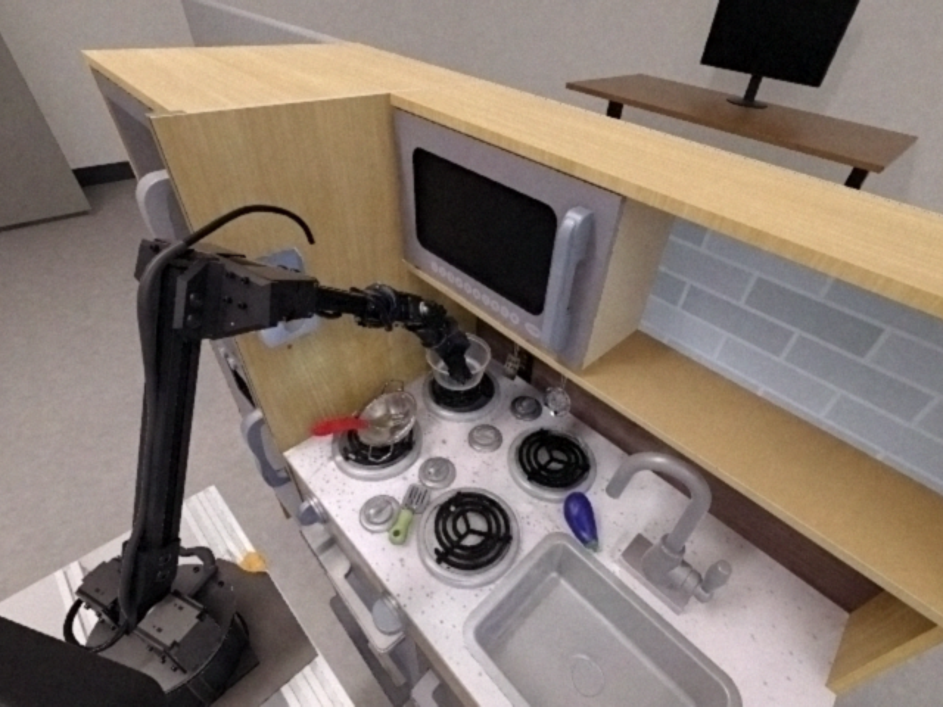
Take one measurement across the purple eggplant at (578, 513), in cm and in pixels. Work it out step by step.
Actual size ≈ 6.9 cm
Opposite edges: (574, 492), (585, 547)
Apparent size = sqrt((585 - 574)^2 + (547 - 492)^2) = 56 px
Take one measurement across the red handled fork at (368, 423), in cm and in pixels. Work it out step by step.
Actual size ≈ 13.4 cm
Opposite edges: (309, 430), (405, 419)
Apparent size = sqrt((405 - 309)^2 + (430 - 419)^2) = 97 px
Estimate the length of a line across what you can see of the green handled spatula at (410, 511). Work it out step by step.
Actual size ≈ 8.9 cm
Opposite edges: (397, 544), (422, 484)
Apparent size = sqrt((422 - 397)^2 + (544 - 484)^2) = 65 px
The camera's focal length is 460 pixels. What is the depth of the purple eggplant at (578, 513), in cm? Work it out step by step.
Depth = focal length * actual size / apparent size = 460 * 6.9 / 56 = 56.7 cm
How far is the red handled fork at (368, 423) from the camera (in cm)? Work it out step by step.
Depth = focal length * actual size / apparent size = 460 * 13.4 / 97 = 63.5 cm
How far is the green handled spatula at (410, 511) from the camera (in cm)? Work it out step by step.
Depth = focal length * actual size / apparent size = 460 * 8.9 / 65 = 63.0 cm
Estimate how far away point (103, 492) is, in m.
1.235
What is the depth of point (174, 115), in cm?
38.5
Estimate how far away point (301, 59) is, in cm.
61.4
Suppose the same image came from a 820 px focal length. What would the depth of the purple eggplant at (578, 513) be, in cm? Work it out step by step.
Depth = focal length * actual size / apparent size = 820 * 6.9 / 56 = 101.0 cm
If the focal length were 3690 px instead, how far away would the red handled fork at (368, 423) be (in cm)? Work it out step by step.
Depth = focal length * actual size / apparent size = 3690 * 13.4 / 97 = 509.8 cm
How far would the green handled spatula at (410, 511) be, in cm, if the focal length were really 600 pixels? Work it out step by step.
Depth = focal length * actual size / apparent size = 600 * 8.9 / 65 = 82.2 cm
